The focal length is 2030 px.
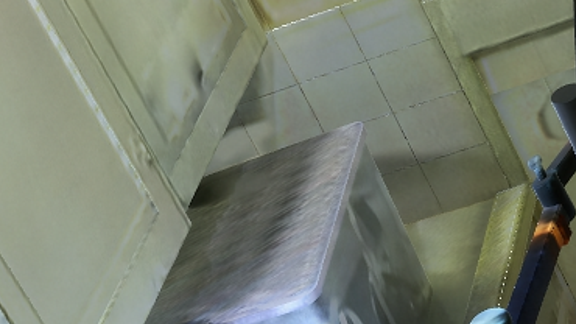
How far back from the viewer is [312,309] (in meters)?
2.345

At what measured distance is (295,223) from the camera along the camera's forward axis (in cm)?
251.3

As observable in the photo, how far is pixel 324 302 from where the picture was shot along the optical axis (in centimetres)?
236.1

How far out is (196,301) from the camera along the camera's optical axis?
8.051ft

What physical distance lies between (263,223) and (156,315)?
7.44 inches

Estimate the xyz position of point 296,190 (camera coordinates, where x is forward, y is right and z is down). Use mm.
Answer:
(2594, 11, 37)

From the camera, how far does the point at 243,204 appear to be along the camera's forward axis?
2633mm

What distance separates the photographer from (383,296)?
2.560 metres

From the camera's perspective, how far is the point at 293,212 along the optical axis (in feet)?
8.341

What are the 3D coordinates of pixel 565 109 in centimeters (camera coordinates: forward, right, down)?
(146.2, 19.9, -3.7)

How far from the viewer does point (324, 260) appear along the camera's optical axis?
238.5cm

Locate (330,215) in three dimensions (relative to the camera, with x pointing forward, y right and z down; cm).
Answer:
(247.8, 5.2, 6.5)

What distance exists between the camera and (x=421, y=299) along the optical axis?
8.841 feet
